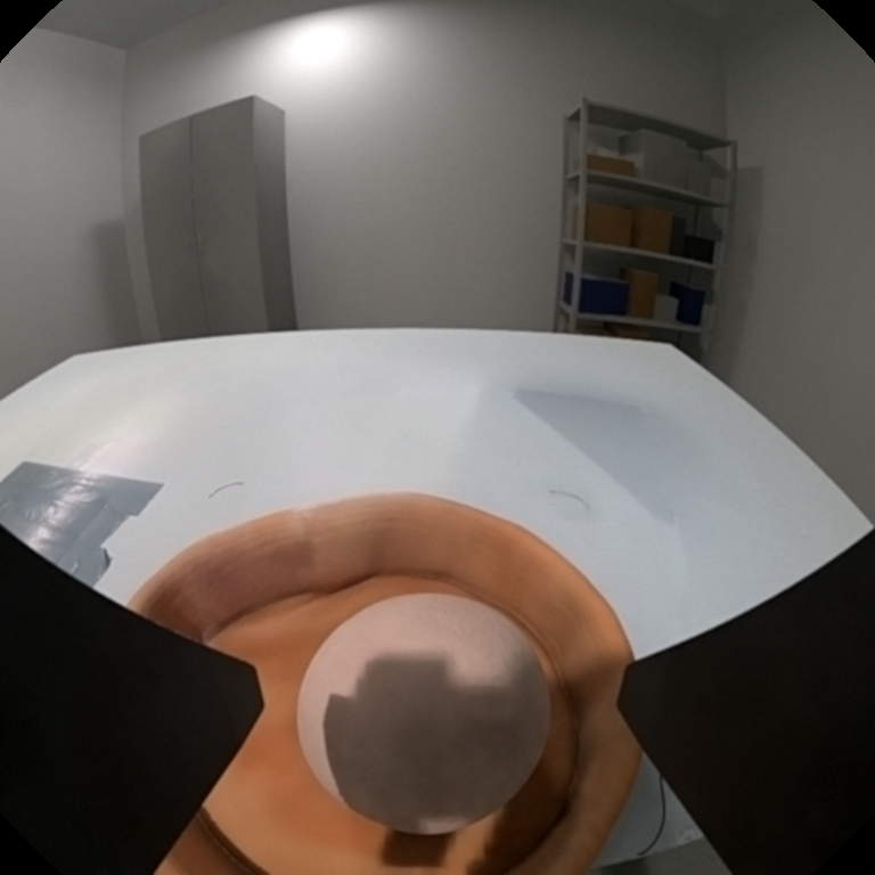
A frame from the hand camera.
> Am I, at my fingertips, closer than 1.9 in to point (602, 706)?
No.
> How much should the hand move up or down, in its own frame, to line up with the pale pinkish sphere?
0.7 in down.
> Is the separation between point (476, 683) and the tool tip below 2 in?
Yes.
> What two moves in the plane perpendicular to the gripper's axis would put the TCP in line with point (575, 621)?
2.4 in right / 1.4 in down.
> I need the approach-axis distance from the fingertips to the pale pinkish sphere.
0.5 in.
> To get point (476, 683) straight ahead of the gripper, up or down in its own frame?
Down.
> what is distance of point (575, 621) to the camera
6.3 in.
